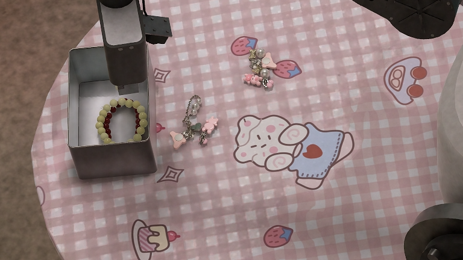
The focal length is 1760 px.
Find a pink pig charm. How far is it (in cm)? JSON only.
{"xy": [266, 83], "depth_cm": 211.9}
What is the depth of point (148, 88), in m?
2.055
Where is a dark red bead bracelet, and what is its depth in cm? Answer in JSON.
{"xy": [106, 127], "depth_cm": 210.2}
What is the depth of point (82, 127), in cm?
211.7
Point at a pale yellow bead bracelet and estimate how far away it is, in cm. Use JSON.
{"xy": [144, 122], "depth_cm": 209.2}
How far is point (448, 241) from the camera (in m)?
1.342
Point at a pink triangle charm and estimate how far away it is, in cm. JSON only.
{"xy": [178, 137], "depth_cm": 208.9}
